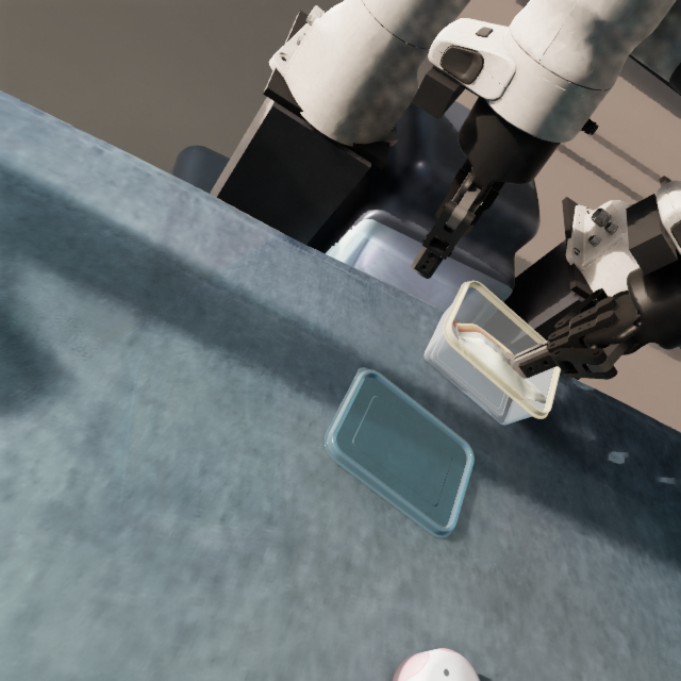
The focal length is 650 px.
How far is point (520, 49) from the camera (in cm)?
45.5
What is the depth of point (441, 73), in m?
0.493
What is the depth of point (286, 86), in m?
0.778
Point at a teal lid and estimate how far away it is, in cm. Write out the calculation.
Pixel: (399, 448)
Opposite edges: (340, 404), (463, 497)
Size in pixels = sqrt((463 - 340)^2 + (497 - 404)^2) = 154 px
True size ≈ 14.7 cm
Distance from the camera = focal length * true size / size in pixels = 650 * 14.7 / 154 = 62.0 cm
